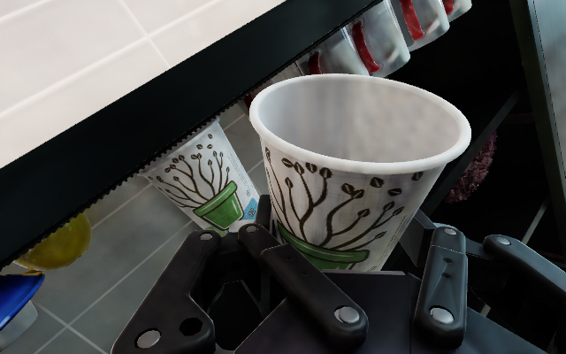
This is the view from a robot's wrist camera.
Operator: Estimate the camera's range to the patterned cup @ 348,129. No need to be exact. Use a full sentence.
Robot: Measured from the camera, the patterned cup @ 348,129 is 7 inches away.
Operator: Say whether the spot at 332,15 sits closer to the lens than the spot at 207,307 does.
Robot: nope
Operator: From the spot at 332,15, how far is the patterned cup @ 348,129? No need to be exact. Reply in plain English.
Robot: Straight-line distance, the spot at 332,15 to the patterned cup @ 348,129: 7 inches.
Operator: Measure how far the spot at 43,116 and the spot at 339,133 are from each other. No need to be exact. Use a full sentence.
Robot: The distance separating the spot at 43,116 and the spot at 339,133 is roughly 19 inches.
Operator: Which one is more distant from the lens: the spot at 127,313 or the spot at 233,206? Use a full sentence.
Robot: Measured from the camera, the farther of the spot at 127,313 and the spot at 233,206 is the spot at 127,313.
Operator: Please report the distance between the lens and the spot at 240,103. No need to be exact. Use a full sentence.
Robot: The z-distance from the camera to the spot at 240,103 is 21 inches.
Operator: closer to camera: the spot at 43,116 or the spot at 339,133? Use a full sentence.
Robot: Of the spot at 43,116 and the spot at 339,133, nearest the camera position is the spot at 339,133.
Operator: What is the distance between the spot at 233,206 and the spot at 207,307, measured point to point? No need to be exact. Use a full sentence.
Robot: The Euclidean distance from the spot at 233,206 to the spot at 207,307 measures 6 inches.
